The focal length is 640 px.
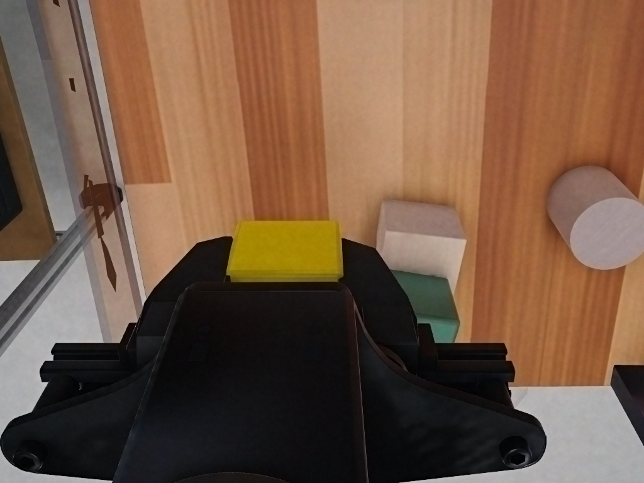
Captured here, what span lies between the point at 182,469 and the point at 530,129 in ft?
0.656

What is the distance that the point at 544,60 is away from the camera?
224 mm

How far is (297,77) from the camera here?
0.756ft

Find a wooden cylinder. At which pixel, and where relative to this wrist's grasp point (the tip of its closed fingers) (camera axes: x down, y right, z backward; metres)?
[594, 207], offset (-0.021, 0.101, -0.039)

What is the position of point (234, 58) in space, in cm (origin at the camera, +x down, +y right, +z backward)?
(-6.5, -3.1, -22.8)

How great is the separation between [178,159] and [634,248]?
0.169 m

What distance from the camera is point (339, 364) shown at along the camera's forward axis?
8.7 cm

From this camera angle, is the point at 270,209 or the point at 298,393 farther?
the point at 270,209

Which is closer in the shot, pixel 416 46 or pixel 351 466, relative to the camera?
pixel 351 466

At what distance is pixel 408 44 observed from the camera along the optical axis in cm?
22.4

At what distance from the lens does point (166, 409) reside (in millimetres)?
80

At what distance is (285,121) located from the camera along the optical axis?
238 millimetres

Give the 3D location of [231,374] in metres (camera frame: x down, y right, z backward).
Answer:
(0.018, -0.012, -0.085)

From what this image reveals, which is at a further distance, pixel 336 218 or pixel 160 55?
pixel 336 218

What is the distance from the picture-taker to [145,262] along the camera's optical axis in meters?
0.269

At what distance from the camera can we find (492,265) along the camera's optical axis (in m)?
0.263

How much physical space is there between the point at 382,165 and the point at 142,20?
0.100 metres

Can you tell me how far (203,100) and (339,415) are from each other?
179 mm
